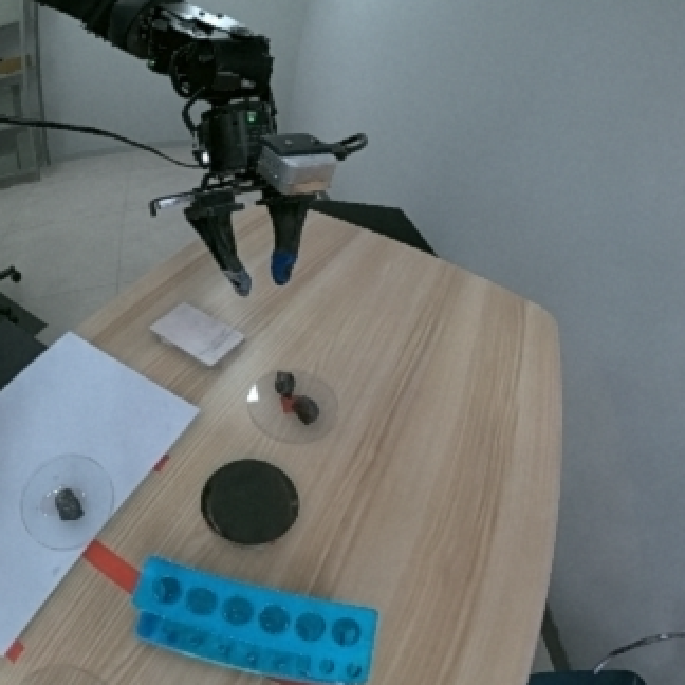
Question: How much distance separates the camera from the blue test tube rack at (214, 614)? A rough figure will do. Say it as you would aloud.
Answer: Eighteen centimetres

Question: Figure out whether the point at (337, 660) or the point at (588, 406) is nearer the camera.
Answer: The point at (337, 660)

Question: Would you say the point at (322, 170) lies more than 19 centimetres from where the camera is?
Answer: Yep

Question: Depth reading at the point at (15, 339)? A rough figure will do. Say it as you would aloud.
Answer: Sixty-four centimetres

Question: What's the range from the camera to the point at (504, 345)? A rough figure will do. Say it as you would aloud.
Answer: Fifty-six centimetres

